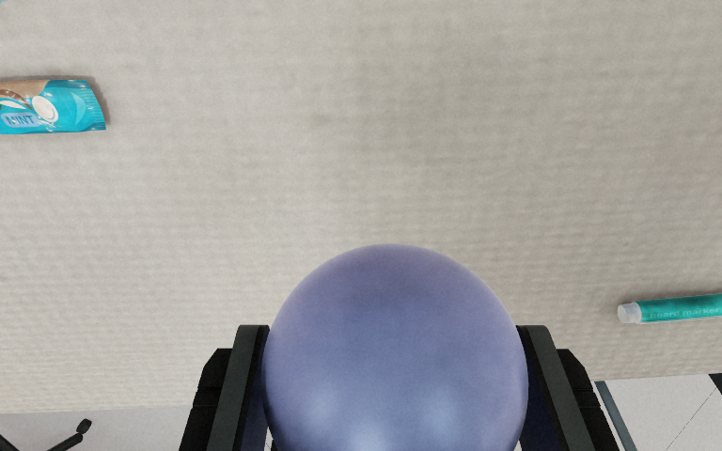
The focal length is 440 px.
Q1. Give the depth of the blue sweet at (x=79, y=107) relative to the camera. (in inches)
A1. 7.9 in

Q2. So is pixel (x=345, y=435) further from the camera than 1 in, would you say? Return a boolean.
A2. True

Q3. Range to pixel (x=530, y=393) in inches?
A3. 4.0 in

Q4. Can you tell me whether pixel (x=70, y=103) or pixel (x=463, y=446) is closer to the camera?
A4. Pixel (x=463, y=446)

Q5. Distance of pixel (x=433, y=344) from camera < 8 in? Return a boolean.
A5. True

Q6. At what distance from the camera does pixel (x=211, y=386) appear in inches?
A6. 4.0 in

